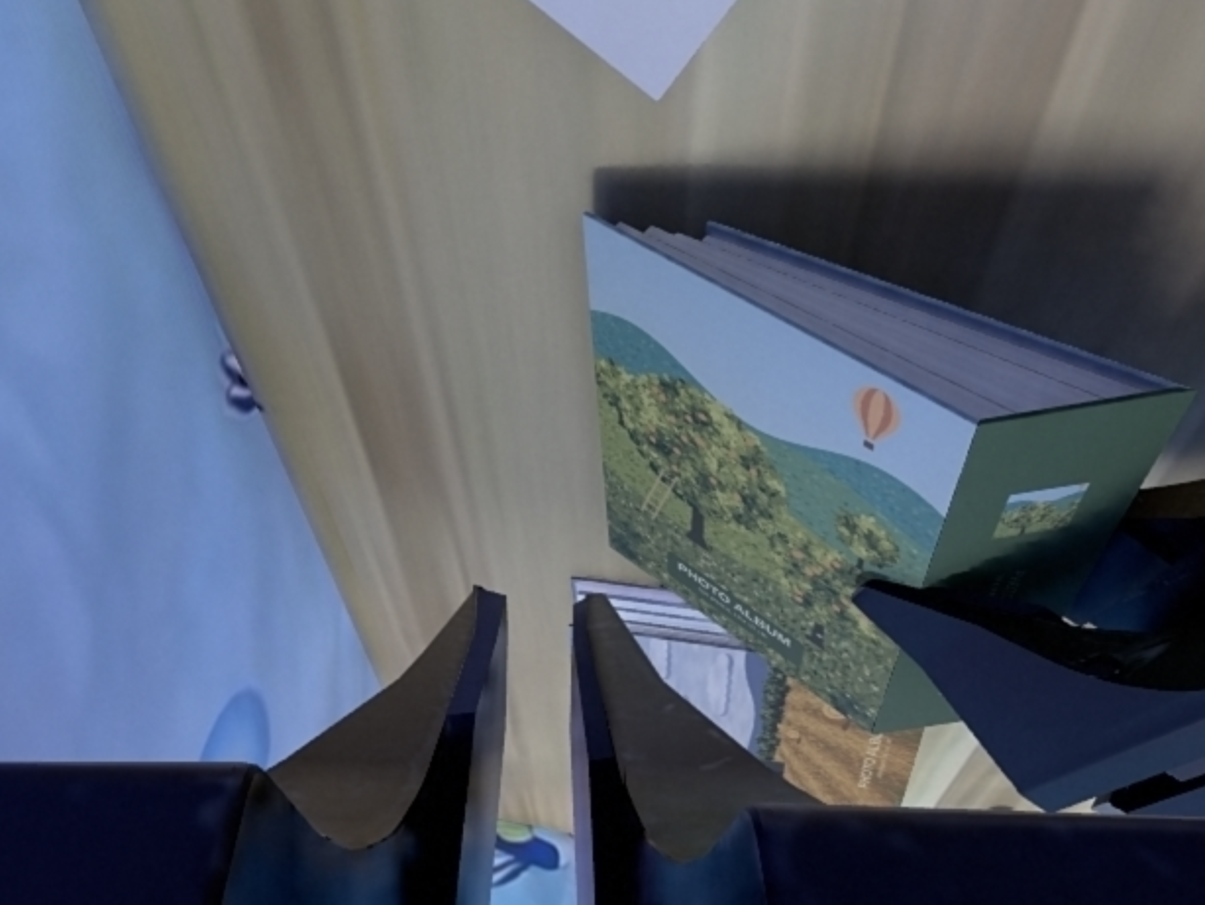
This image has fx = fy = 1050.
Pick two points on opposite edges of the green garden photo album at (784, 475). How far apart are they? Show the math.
True size: about 16.5 cm
Edges: (598, 410), (1085, 580)
Apparent size = sqrt((1085 - 598)^2 + (580 - 410)^2) = 516 px
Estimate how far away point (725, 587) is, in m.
0.400
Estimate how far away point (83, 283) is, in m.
0.324
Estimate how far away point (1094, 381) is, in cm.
25.5
